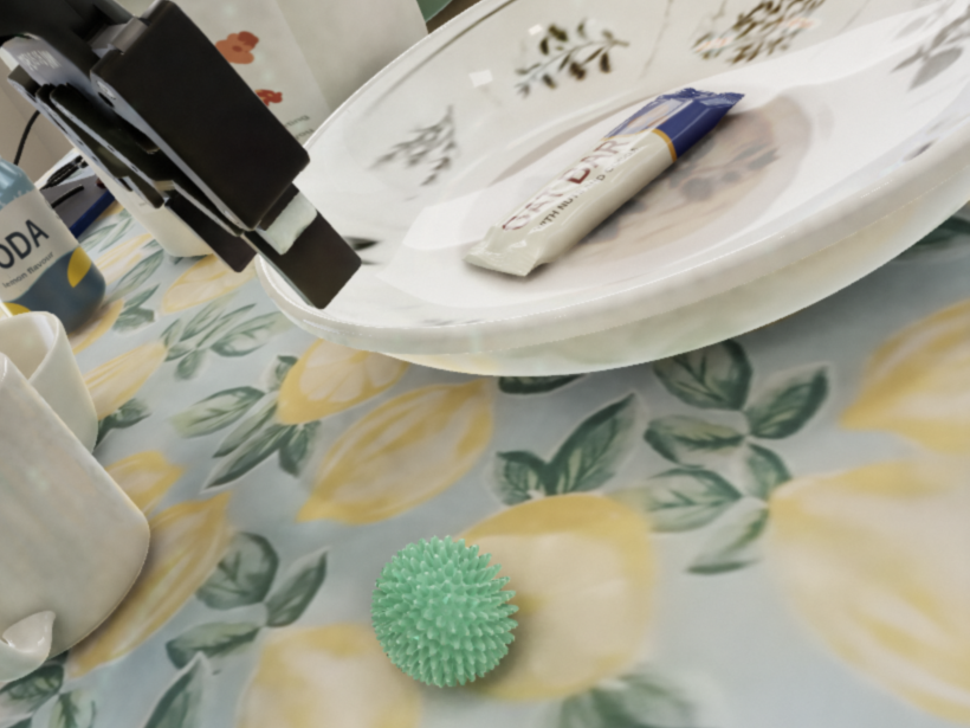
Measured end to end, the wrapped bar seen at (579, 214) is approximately thirteen centimetres.
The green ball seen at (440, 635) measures four centimetres across.
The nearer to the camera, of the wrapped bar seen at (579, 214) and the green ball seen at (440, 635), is the green ball.
